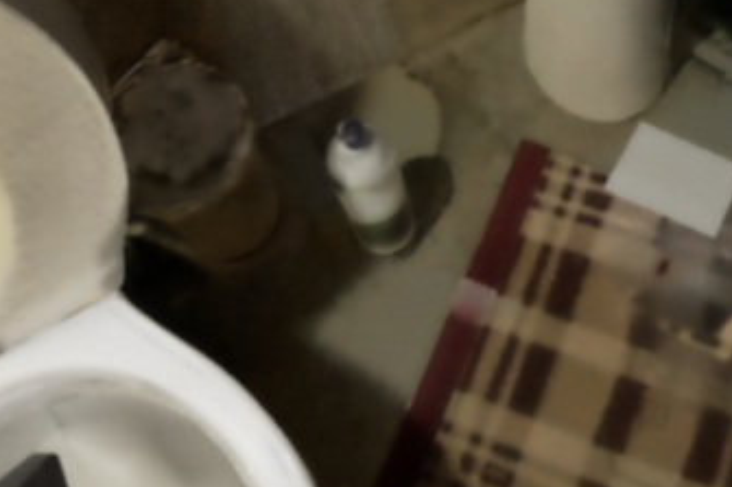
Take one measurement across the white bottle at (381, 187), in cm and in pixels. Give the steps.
Actual span ~ 7.4 cm
Opposite edges: (341, 203), (403, 179)
Apparent span = sqrt((403 - 341)**2 + (203 - 179)**2) = 66 px
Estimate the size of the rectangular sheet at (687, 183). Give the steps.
Actual span ~ 14.8 cm
Opposite edges: (622, 155), (730, 202)
Apparent span = sqrt((730 - 622)**2 + (202 - 155)**2) = 118 px
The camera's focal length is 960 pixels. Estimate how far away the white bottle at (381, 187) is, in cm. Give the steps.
Distance = focal length * actual span / apparent span = 960 * 7.4 / 66 = 107.6 cm
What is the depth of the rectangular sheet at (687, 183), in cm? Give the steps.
Distance = focal length * actual span / apparent span = 960 * 14.8 / 118 = 120.4 cm
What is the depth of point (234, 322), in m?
1.19
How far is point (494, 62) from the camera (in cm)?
134.1
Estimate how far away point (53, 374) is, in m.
0.74
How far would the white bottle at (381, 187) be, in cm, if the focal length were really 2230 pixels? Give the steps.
Distance = focal length * actual span / apparent span = 2230 * 7.4 / 66 = 250.0 cm
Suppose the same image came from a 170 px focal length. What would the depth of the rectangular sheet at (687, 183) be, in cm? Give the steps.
Distance = focal length * actual span / apparent span = 170 * 14.8 / 118 = 21.3 cm
